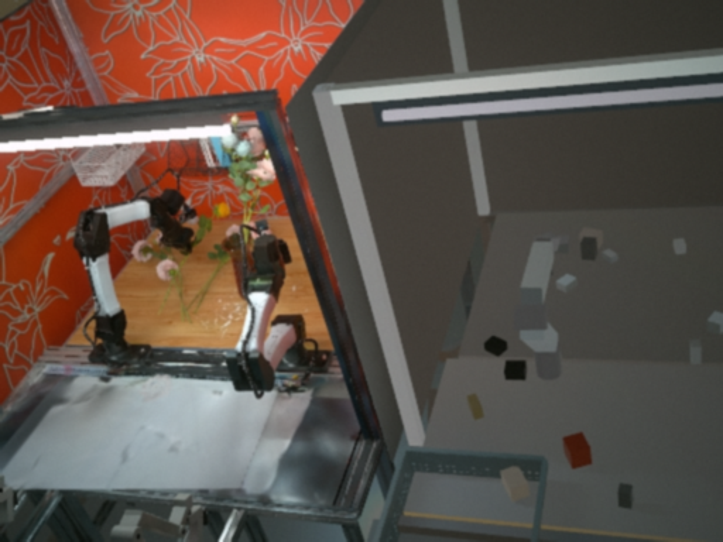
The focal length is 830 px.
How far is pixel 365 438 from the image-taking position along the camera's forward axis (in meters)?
2.107

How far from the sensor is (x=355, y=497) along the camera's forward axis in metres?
1.970

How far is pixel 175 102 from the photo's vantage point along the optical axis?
1635mm

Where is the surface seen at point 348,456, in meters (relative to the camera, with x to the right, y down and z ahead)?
(-0.033, 0.462, 2.072)

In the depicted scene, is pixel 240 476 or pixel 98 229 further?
pixel 98 229

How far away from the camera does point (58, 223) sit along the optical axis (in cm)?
279.9

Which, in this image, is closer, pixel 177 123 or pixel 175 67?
pixel 177 123

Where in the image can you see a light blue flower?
[245,146]

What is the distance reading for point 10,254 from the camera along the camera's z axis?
2.595 meters

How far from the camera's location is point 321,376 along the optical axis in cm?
233.4

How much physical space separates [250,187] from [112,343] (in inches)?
25.08

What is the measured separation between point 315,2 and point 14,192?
111.1 centimetres

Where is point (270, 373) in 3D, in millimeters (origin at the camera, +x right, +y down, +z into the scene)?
(-230, 259, 2103)

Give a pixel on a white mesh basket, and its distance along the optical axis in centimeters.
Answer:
[117, 163], 295.3 centimeters

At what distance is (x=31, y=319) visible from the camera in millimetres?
2680

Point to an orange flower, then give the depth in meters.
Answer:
[222, 209], 2.877 meters

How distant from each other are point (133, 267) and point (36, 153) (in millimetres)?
549

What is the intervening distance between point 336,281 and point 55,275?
134.9 cm

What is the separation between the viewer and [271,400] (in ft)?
7.523

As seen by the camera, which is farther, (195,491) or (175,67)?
(175,67)
